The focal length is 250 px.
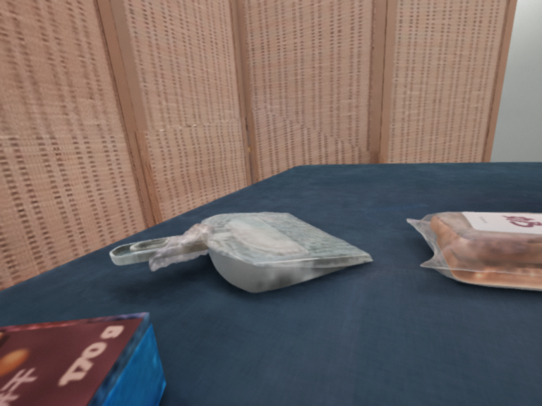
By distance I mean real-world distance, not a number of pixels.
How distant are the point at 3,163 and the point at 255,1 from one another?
36.76 inches

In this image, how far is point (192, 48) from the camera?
795 millimetres

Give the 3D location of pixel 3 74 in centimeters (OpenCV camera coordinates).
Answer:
(-46.5, -22.4, 42.7)

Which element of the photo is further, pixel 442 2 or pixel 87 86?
pixel 442 2

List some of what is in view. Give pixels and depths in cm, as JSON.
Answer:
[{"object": "dustpan", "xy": [262, 247], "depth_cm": 19.4}]

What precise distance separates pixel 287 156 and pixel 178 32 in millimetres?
557

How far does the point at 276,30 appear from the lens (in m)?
0.917

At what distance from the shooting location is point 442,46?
2.780ft

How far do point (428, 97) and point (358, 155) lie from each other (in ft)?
1.014

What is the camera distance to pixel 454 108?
91.4 cm

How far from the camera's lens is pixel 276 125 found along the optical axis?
1014mm

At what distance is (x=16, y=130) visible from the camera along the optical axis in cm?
44.6

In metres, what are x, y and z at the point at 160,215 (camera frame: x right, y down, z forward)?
(-0.333, 0.037, 0.741)

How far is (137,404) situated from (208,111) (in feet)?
2.939

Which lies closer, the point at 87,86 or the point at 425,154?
the point at 87,86

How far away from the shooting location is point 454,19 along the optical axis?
0.831m

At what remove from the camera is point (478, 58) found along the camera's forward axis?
0.880m

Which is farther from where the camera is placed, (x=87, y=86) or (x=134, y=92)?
(x=134, y=92)
